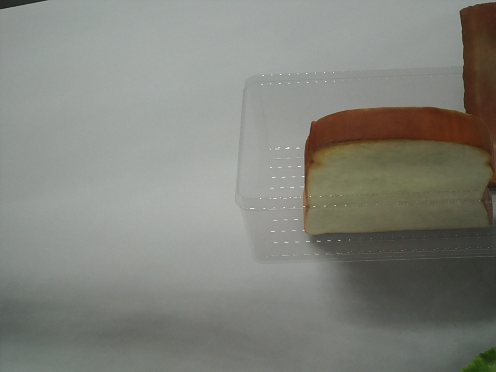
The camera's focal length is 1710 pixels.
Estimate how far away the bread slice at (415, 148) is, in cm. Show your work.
Actual span ≈ 9.9 cm
Edge pixels: (304, 153), (493, 145)
Span in pixels = √((493 - 304)² + (153 - 145)²) = 189 px
Distance from the camera = focal length · actual span / span in pixels = 1710 · 9.9 / 189 = 89.6 cm
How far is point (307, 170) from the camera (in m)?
0.92
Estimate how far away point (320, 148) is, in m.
0.89
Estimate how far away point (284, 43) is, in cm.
119.4
